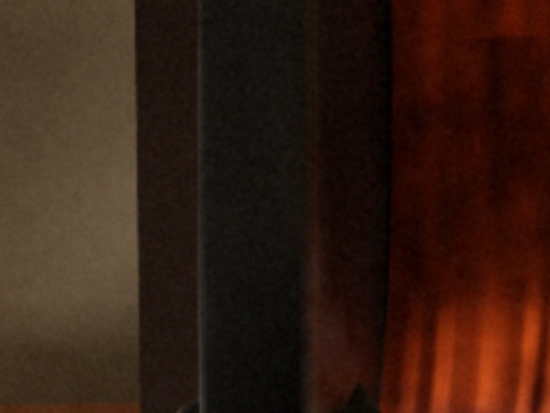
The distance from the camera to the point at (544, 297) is 113 millimeters.
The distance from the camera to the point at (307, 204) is 84 millimeters.
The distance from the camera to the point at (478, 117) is 111 millimeters.
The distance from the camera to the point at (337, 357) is 95 millimeters.
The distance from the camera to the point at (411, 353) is 117 millimeters.
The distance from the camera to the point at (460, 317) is 115 millimeters.
